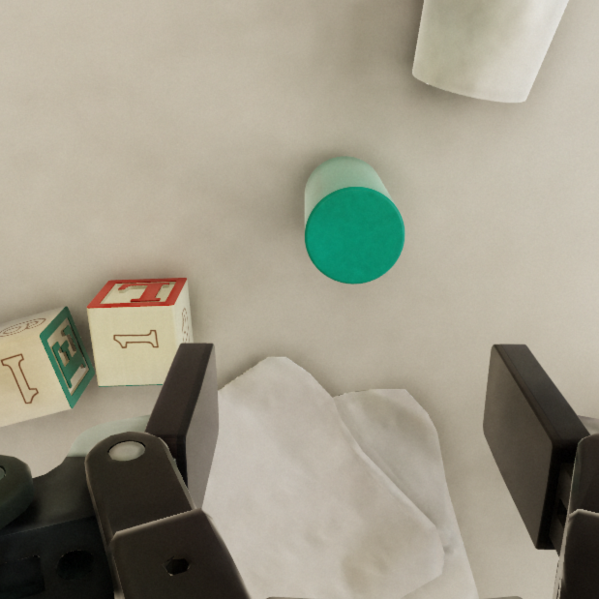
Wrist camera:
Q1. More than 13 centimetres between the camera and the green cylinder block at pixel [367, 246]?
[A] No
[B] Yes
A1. [B]

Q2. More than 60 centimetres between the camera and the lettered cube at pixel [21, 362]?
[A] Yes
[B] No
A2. [B]

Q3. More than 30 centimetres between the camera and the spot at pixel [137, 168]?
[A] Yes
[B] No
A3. [B]

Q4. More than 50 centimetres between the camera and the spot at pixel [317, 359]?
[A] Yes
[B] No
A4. [B]

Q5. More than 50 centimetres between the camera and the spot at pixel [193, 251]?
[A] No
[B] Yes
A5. [A]

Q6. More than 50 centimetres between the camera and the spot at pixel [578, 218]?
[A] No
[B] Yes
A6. [A]

